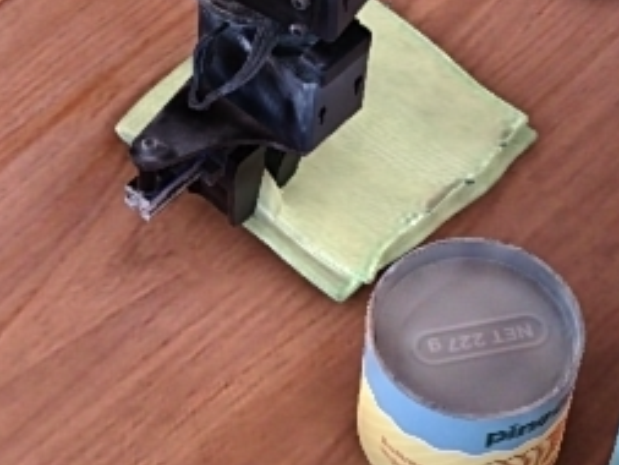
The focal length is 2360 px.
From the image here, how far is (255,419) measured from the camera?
0.752 metres

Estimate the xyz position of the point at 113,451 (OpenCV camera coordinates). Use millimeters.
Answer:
(-62, 69, 743)

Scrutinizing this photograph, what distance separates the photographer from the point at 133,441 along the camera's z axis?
74.6cm

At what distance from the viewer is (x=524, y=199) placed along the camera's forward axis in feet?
2.654

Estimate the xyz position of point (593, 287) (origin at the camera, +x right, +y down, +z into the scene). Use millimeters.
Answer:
(94, 18, 788)

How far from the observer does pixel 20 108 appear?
82.3 centimetres

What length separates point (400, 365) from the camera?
0.708 m

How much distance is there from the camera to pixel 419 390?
704 mm

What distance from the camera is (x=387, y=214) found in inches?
31.16

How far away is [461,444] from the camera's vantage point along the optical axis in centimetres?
70.3

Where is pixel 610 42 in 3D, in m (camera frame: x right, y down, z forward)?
(0.108, -0.068, 0.852)

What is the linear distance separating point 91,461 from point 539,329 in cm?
14.6

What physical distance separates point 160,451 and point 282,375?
0.159 feet

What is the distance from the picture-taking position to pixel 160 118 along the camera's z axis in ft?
2.368

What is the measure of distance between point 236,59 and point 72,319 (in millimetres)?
116
